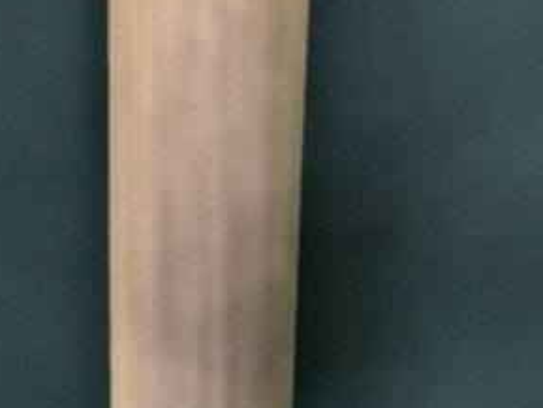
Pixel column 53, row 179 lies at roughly 5.3 inches from the camera.
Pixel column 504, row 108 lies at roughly 5.3 inches from the camera.
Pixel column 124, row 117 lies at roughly 4.7 inches from the camera.
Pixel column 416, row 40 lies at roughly 5.1 inches from the camera.
